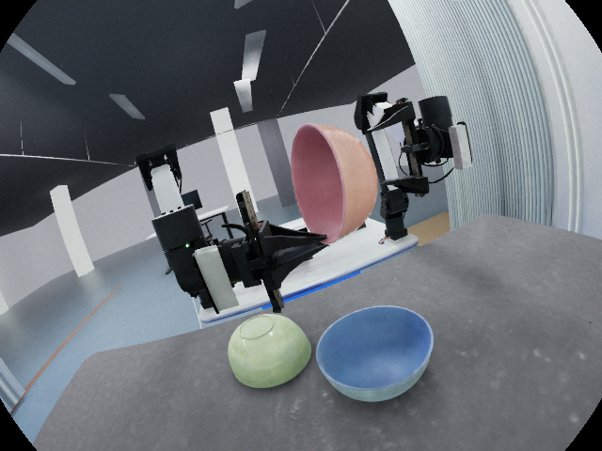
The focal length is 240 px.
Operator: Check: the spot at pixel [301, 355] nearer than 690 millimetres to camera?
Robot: Yes
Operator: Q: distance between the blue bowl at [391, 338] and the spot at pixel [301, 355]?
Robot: 141 millimetres or so.
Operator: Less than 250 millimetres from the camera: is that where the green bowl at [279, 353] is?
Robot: No
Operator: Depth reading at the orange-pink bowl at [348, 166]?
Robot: The camera is 218 millimetres from the orange-pink bowl at [348, 166].
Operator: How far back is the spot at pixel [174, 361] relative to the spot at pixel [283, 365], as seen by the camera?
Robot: Close to 90 millimetres.
